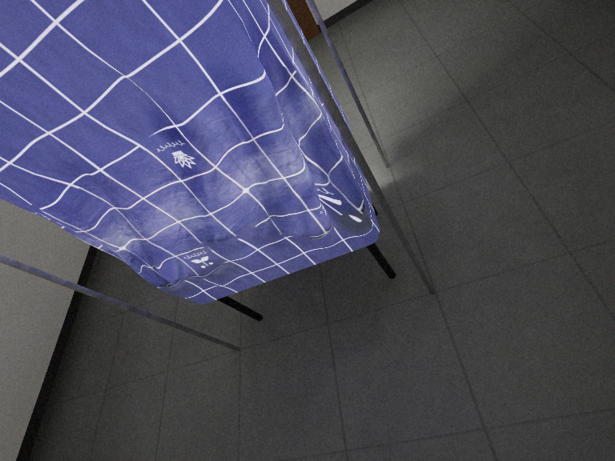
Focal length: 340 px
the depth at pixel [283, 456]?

Close to 165 centimeters.

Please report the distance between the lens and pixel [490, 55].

About 233 centimeters.

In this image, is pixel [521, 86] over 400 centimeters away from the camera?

No

